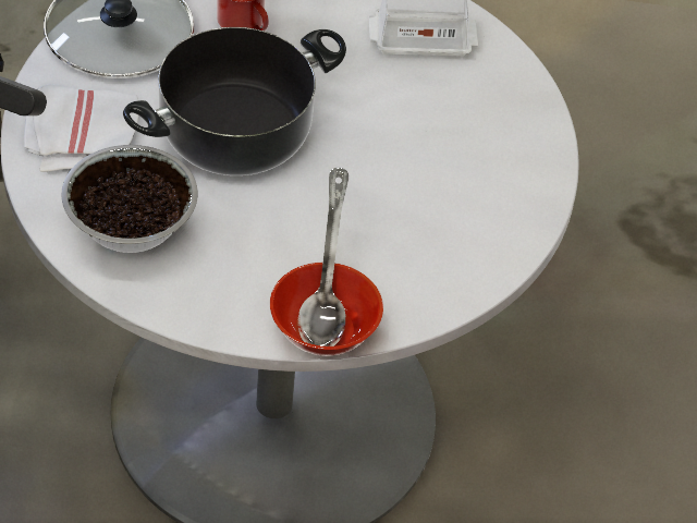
- Tell me the distance between the camera and the metal bowl at pixel column 104, row 161. Measure in centimetres. Digits only.
= 300
- How far into the scene is the steel spoon at pixel column 314, row 324, counting from the camera? Measure in centimetres. Digits only.
= 289
- Which is the far one, the spot at pixel column 247, row 386 or the black pot at pixel column 231, row 73?
= spot at pixel column 247, row 386
- At what distance from the camera does the spot at pixel column 655, row 274 appear? Measure in centimetres. Digits only.
= 400
- Give me the range from the camera to the clear butter dish at pixel column 376, row 38. Measure in centimetres. Digits only.
= 329
- I need the depth offset of the spot at pixel column 645, row 311 relative to the spot at pixel column 455, row 98, please. Measure in centimetres. Digits only.
= 70
